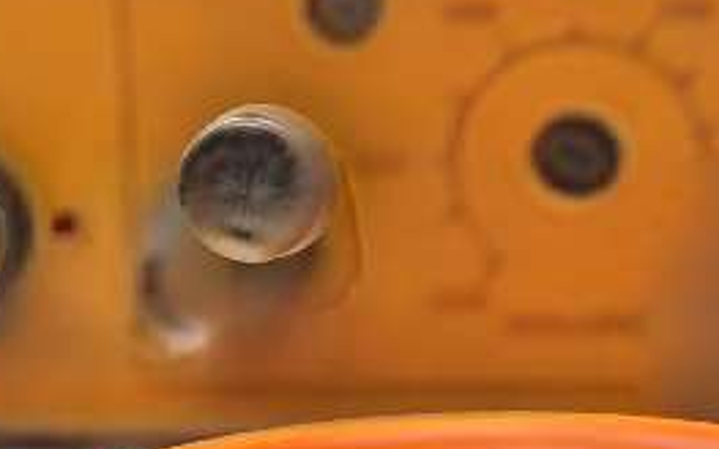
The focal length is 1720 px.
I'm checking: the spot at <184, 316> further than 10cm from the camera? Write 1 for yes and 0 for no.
1
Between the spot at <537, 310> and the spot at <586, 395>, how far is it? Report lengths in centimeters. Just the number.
1.1
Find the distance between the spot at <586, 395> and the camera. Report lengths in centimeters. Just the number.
19.2
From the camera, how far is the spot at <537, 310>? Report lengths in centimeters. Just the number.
19.2
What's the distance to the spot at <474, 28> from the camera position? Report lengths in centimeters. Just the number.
18.9
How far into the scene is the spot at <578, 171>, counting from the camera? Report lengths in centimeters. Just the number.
18.9
